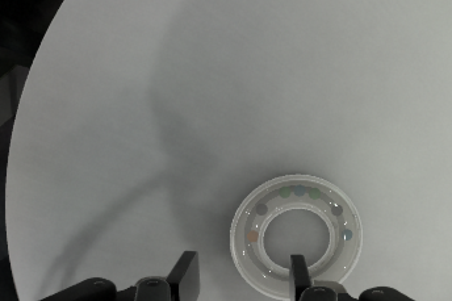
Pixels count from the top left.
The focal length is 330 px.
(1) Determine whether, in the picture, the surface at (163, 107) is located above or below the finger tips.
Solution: above
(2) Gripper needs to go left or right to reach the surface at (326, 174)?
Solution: right
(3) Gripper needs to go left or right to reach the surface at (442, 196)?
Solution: right
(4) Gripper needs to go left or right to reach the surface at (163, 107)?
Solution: left
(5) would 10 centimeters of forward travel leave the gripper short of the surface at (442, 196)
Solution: no
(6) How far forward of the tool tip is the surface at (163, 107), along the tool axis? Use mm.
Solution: roughly 65 millimeters
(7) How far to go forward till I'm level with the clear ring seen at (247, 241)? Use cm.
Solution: roughly 4.2 centimeters
